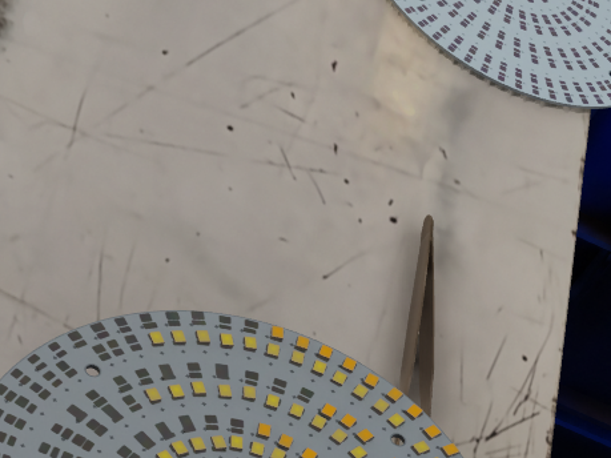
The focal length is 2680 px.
Question: I want to know how far the tweezers at (425,309) is from the camera.
(a) 173.3 centimeters
(b) 16.9 centimeters
(c) 36.7 centimeters
(d) 79.7 centimeters
Answer: (d) 79.7 centimeters

Question: Work out how far pixel (470,280) is from the camera's viewpoint.
(a) 82.2 centimeters
(b) 151.6 centimeters
Answer: (a) 82.2 centimeters

Question: camera distance: pixel (65,422) less than pixel (599,426)?
(a) No
(b) Yes
Answer: (b) Yes

Question: From the camera's point of view, is pixel (585,180) or pixel (534,454) farther away?
(a) pixel (534,454)
(b) pixel (585,180)
Answer: (b) pixel (585,180)

Question: Can you measure pixel (128,308) to the tweezers at (425,309)?
(a) 17.5 centimeters
(b) 9.7 centimeters
(c) 3.0 centimeters
(d) 5.4 centimeters
Answer: (b) 9.7 centimeters

Question: Let me know the depth of pixel (486,449).
(a) 77.7 centimeters
(b) 146.3 centimeters
Answer: (a) 77.7 centimeters

Question: What's the depth of pixel (128,308) in this frame?
(a) 35.8 centimeters
(b) 17.0 centimeters
(c) 75.1 centimeters
Answer: (c) 75.1 centimeters

